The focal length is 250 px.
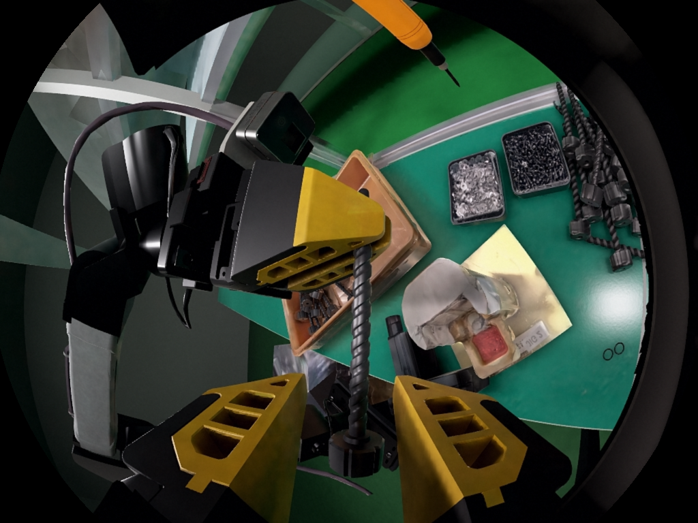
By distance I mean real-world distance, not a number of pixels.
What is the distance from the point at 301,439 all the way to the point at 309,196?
0.323m

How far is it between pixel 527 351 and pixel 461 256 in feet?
0.513

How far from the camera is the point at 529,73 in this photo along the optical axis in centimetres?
23.2

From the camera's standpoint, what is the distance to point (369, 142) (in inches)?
20.83

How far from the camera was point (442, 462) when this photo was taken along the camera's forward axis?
36mm

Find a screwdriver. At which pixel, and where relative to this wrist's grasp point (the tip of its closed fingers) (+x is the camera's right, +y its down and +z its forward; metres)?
[401, 15], offset (0.046, -0.263, 0.048)

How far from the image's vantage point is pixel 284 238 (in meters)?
0.094

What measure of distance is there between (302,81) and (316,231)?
1419 mm

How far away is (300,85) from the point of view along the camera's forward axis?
110.0 centimetres

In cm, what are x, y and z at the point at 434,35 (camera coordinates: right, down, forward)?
(20.6, -54.3, 39.4)

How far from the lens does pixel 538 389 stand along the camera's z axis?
0.199 m

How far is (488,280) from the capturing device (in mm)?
215

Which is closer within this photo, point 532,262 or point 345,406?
point 532,262

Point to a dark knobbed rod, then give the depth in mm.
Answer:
(592, 192), 148 mm

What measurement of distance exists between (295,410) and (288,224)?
69 millimetres

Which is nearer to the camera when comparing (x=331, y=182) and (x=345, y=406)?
(x=331, y=182)

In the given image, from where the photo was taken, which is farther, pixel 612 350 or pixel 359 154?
pixel 359 154

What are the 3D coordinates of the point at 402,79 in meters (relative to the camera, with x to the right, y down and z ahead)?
(0.126, -0.431, 0.466)

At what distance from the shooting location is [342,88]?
27.39 inches
